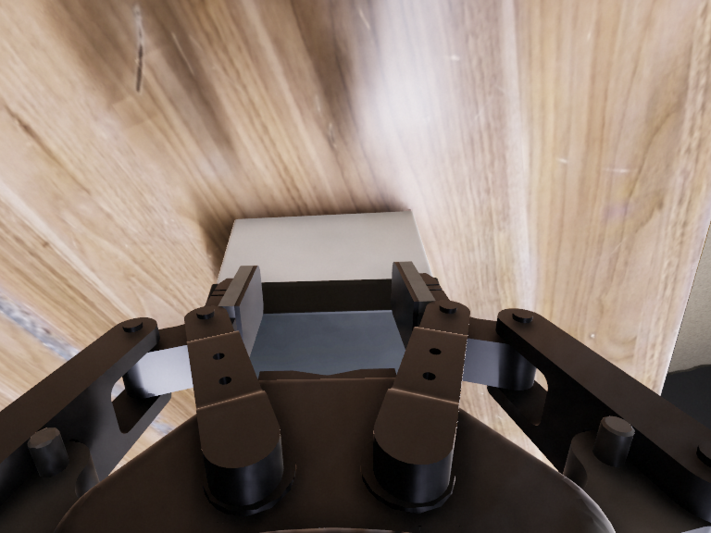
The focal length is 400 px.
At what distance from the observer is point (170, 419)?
385 mm

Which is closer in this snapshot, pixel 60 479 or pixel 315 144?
pixel 60 479

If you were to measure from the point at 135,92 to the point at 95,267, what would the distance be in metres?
0.13

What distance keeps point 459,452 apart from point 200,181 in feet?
0.67

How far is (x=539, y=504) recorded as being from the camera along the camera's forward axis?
62 millimetres

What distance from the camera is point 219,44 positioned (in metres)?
0.18

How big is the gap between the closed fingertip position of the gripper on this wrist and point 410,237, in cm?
8.7

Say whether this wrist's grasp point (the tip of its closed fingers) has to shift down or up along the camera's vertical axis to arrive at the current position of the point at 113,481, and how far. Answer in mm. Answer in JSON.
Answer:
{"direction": "down", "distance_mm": 26}

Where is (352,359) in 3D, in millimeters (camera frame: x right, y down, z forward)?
(-2, 47, 206)

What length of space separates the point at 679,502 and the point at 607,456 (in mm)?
10

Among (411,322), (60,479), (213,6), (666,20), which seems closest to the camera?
(60,479)

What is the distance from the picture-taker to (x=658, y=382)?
15.34 inches

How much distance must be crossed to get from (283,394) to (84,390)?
0.04 m

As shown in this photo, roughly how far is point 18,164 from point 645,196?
36.3 centimetres

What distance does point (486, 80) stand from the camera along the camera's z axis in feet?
0.67

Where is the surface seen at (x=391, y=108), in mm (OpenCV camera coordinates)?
(18, -81, 208)

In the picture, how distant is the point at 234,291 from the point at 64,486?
0.07 meters

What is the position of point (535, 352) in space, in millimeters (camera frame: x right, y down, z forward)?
(42, 20, 98)

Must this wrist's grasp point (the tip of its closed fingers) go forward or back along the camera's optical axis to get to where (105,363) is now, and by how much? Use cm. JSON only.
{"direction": "back", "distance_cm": 6.7}

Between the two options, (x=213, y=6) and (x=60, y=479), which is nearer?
(x=60, y=479)

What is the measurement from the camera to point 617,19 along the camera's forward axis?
0.19 metres

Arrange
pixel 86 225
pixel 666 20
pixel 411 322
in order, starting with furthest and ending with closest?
1. pixel 86 225
2. pixel 666 20
3. pixel 411 322

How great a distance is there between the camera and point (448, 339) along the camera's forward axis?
0.09 meters

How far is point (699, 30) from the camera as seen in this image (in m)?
0.20

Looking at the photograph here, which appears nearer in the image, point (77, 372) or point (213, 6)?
point (77, 372)

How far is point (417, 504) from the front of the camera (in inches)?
2.34

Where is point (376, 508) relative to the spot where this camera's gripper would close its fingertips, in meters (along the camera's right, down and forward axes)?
(0.015, 0.027, -0.096)
